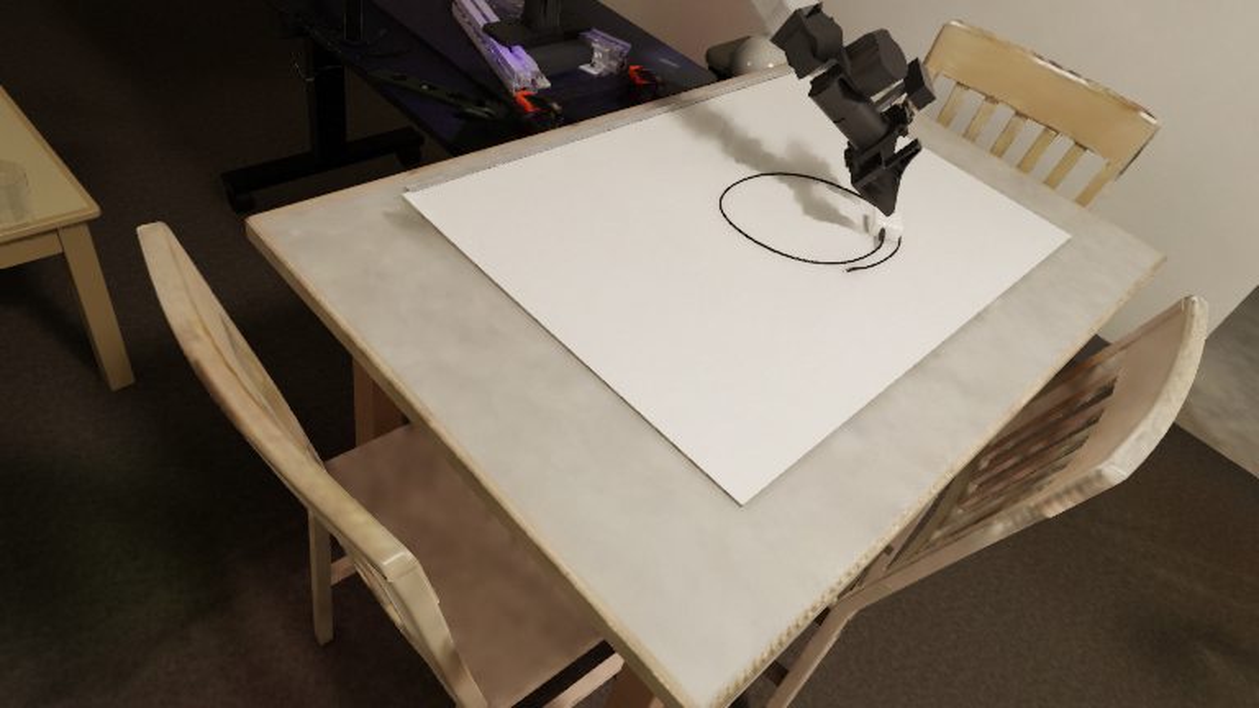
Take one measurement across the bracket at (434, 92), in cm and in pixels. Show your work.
True size: about 21.4 cm
Edges: (368, 73), (497, 111)
Apparent size = sqrt((497 - 368)^2 + (111 - 73)^2) = 134 px
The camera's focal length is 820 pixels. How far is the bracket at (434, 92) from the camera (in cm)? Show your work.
Distance from the camera = focal length * true size / apparent size = 820 * 21.4 / 134 = 131.0 cm
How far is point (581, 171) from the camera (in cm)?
117.6
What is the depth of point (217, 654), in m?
1.342
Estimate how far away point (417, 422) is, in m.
0.831
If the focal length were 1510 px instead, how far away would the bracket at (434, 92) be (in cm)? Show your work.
Distance from the camera = focal length * true size / apparent size = 1510 * 21.4 / 134 = 241.1 cm
